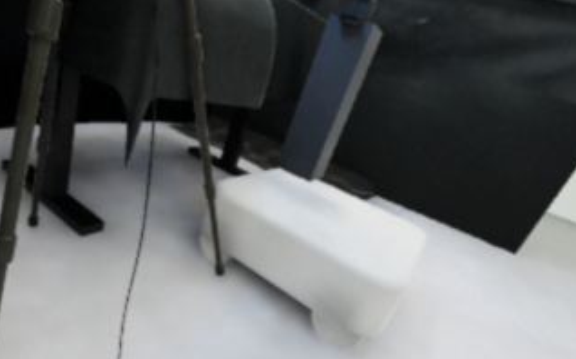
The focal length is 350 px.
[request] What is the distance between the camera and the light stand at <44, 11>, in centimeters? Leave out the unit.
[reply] 35.4
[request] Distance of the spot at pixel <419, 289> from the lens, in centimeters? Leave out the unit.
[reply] 130.0
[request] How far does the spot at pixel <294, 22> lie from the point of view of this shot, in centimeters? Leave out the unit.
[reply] 113.7
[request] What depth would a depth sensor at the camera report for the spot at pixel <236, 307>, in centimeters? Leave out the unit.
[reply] 82.9
